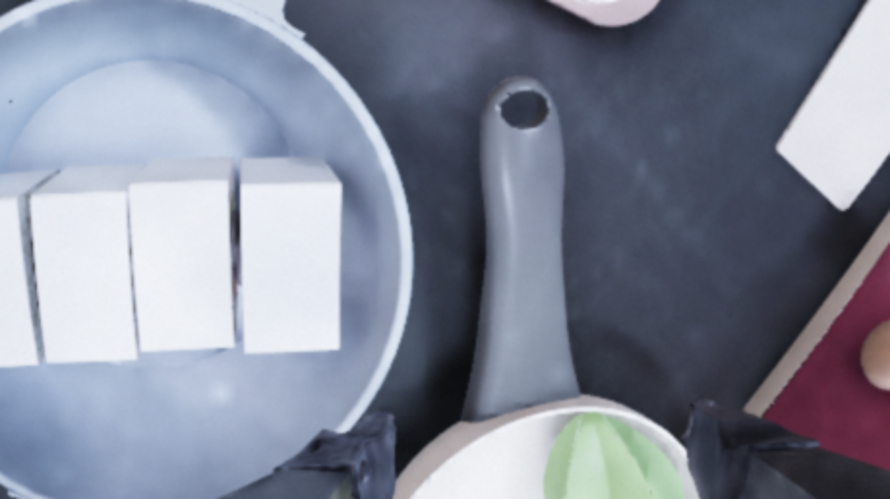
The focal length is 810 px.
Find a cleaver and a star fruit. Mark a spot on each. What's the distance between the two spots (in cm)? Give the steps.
Cleaver: at (861, 86), depth ≈ 25.8 cm
Star fruit: at (625, 490), depth ≈ 24.0 cm
Difference in the image plane ≈ 16.1 cm
Depth difference = 25.8 - 24.0 = 1.8 cm
Total distance = sqrt(difference in the image plane^2 + depth difference^2) = sqrt(16.1^2 + 1.8^2) = 16.2 cm
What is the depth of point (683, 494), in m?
0.256
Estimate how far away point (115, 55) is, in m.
0.176
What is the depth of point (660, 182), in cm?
24.9
